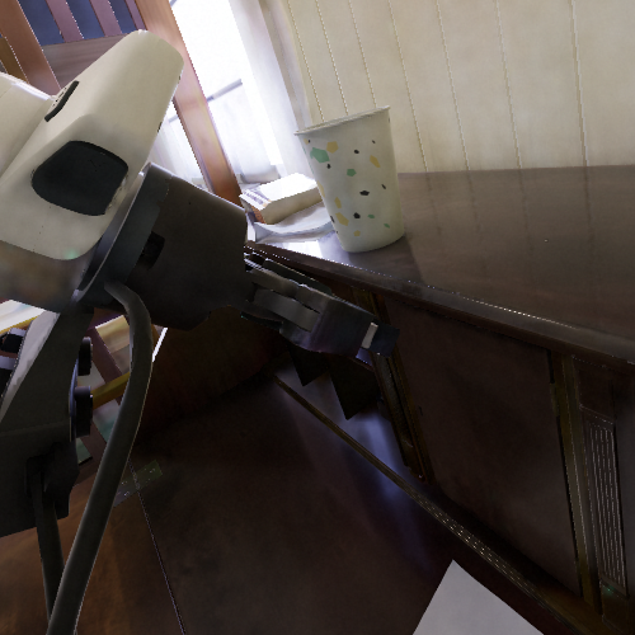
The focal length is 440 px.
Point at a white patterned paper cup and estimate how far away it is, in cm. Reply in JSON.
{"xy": [371, 210], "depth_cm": 36.7}
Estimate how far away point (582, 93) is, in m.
0.444
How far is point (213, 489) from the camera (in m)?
0.524
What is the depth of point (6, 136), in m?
0.154
